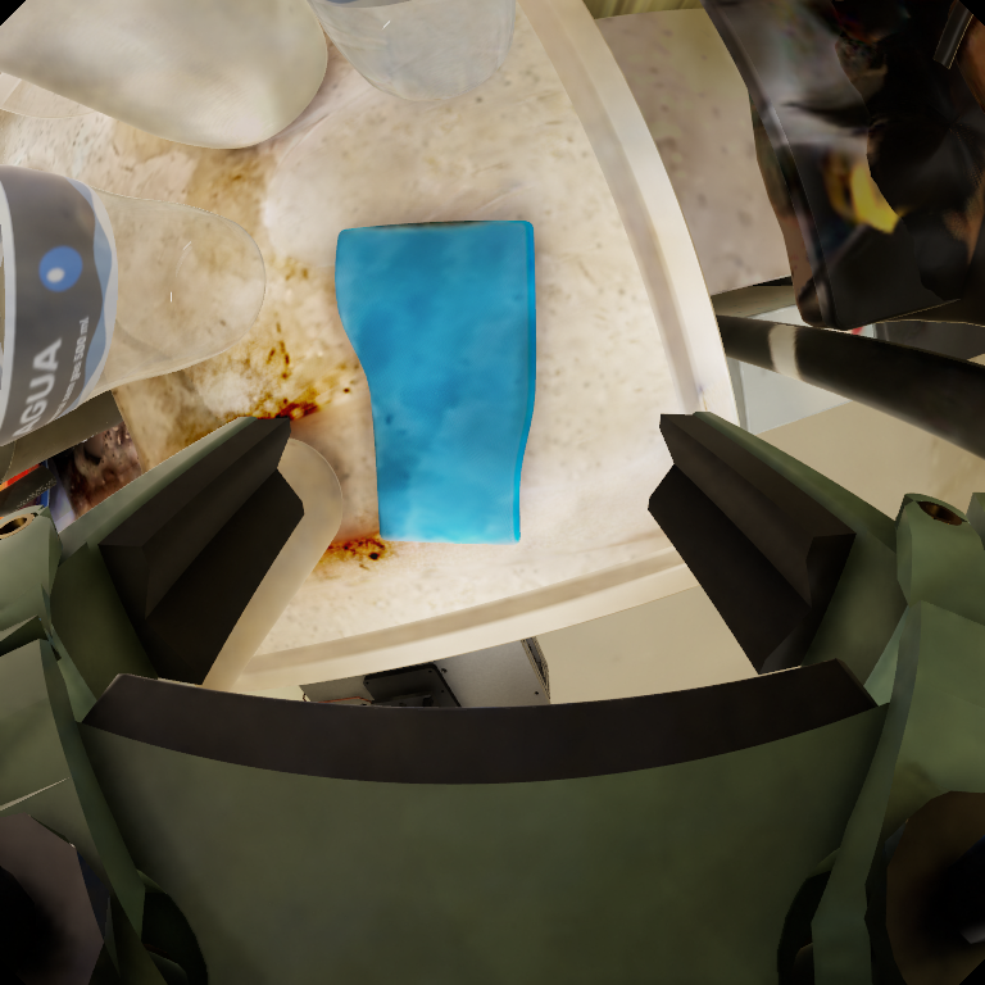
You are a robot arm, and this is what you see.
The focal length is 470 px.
If I want the jaws centered on the surface at column 312, row 606 vertically in the wrist view, how far up or down do I go? [cm]

down by 13 cm

Should the TCP slide left or right to align with the surface at column 189, row 377?

left

how do i move the hand so it points straight at the surface at column 163, row 91, left/right and up/down
[cm]

left by 10 cm, then up by 11 cm

